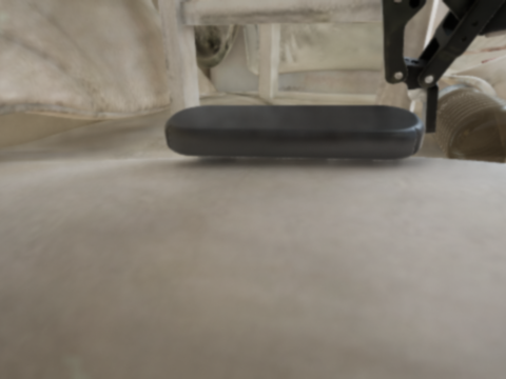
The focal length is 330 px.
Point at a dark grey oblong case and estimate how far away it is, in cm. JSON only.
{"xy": [188, 135], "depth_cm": 13.9}
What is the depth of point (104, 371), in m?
0.071
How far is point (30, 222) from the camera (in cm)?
11.5
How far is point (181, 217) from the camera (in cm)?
10.5
